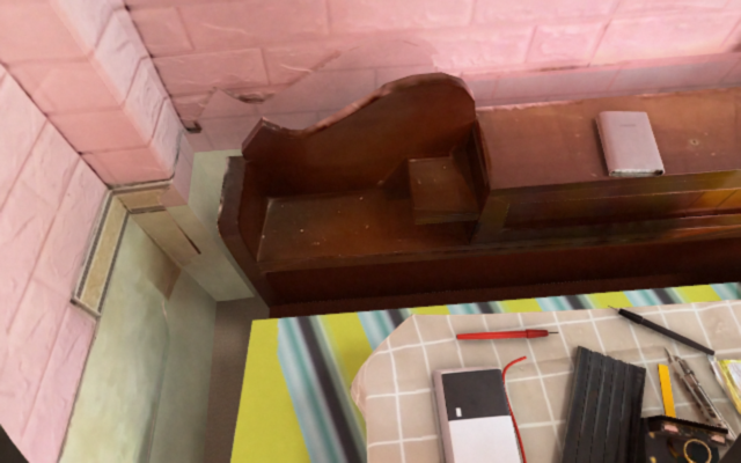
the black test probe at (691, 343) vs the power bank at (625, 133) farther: the power bank
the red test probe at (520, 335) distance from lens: 19 inches
